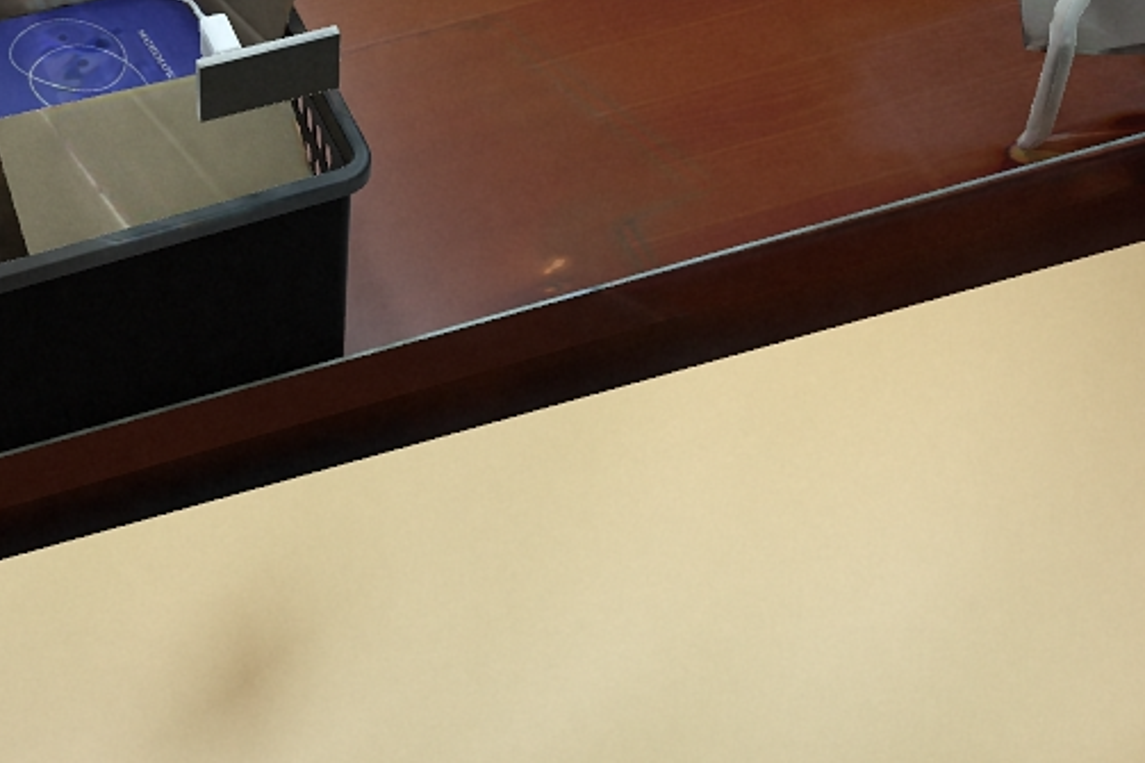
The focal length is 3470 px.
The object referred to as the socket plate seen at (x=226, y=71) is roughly 0.14 m long.
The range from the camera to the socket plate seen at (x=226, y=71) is 3.18 m.
